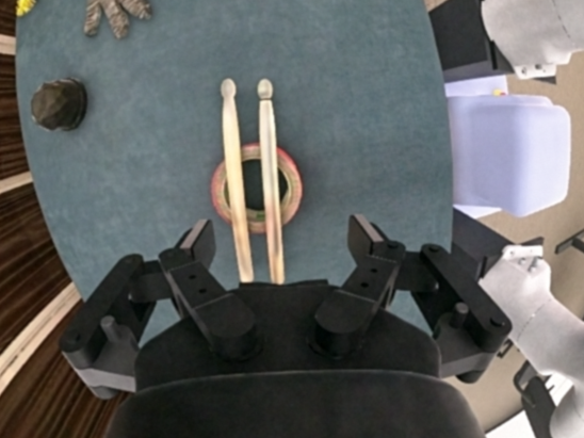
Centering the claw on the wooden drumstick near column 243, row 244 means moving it 0.04 metres left and 0.08 metres down.
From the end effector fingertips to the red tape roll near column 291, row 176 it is 0.14 metres.
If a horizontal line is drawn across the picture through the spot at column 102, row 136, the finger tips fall below it.
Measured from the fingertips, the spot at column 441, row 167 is 0.30 metres away.
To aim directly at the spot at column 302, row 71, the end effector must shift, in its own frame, up.
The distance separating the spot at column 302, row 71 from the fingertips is 0.23 metres.
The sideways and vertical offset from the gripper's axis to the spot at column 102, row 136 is 0.26 metres left and 0.06 metres up.
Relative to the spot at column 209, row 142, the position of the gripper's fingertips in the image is lower.
